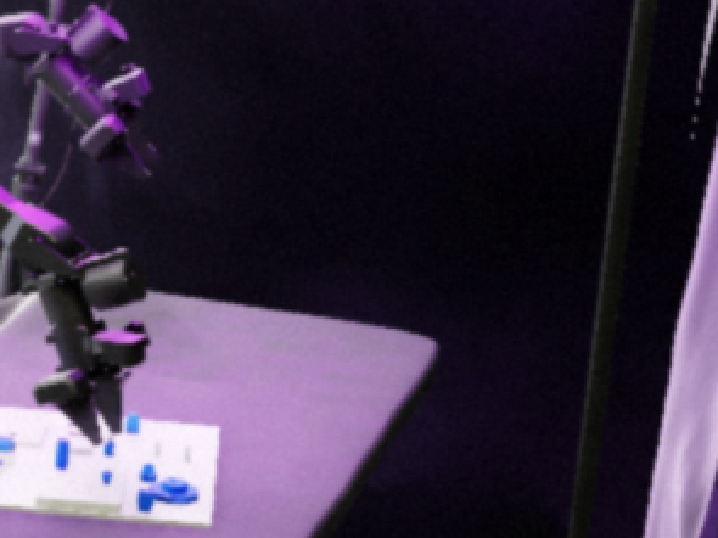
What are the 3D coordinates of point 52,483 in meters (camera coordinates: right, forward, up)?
(-0.379, 4.249, -0.265)

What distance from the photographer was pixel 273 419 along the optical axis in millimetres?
4649

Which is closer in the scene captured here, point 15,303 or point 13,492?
point 13,492

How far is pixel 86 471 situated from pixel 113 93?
67.0cm

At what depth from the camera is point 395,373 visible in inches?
193.34

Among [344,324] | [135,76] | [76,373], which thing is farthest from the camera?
[344,324]

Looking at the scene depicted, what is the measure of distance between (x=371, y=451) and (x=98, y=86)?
2.135 feet

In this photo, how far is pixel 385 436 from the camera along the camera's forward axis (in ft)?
15.27

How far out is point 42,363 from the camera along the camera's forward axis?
15.698 feet

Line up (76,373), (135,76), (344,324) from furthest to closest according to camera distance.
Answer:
(344,324) → (135,76) → (76,373)

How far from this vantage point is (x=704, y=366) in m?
4.56

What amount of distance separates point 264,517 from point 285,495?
94mm

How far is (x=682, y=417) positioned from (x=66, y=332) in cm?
89.7

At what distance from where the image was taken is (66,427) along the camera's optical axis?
4480 millimetres

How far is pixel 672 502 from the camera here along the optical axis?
4.58m

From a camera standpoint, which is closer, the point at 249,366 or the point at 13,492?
the point at 13,492

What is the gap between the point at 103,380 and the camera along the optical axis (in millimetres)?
4291

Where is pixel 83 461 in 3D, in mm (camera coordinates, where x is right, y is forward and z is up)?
(-347, 4341, -243)

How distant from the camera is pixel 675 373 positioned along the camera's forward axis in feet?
15.72

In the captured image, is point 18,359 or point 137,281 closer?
point 137,281

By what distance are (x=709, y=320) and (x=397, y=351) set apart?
0.58 meters

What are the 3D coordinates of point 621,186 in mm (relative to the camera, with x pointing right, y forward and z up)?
(232, 3054, 73)

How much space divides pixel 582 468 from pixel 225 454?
141.5 centimetres
